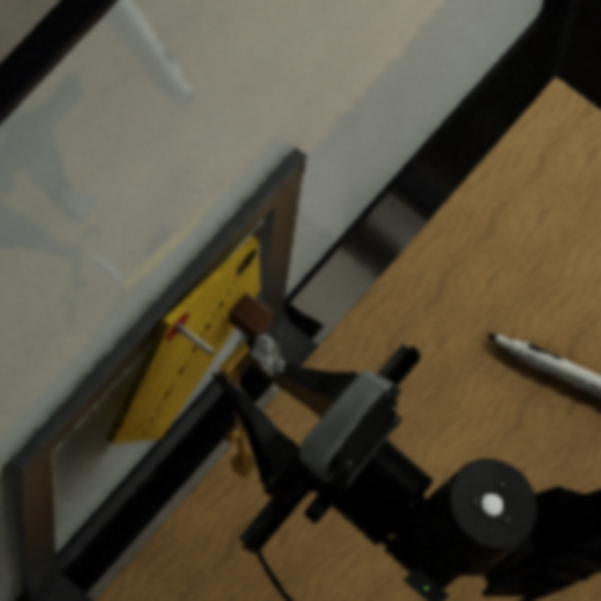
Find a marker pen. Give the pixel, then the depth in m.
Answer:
(585,380), 2.619 m

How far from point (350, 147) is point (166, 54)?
22.68 inches

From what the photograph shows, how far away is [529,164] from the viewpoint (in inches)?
106.02

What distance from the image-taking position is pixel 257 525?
2.315 metres

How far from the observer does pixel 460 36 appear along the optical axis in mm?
2596

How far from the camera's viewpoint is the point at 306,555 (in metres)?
2.584

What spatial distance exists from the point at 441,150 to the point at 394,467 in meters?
1.183

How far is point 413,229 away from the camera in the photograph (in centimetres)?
344.1

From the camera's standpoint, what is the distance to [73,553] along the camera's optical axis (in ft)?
8.609

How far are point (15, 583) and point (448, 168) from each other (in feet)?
3.334

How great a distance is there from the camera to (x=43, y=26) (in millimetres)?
1795

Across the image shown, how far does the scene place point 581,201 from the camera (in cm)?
268.3

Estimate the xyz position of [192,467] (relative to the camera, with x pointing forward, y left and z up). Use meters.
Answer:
(2.657, 0.081, -0.125)

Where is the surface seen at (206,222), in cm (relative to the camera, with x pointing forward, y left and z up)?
(231.9, 6.2, 5.1)

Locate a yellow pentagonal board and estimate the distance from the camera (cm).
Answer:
(229,280), 238.3 cm
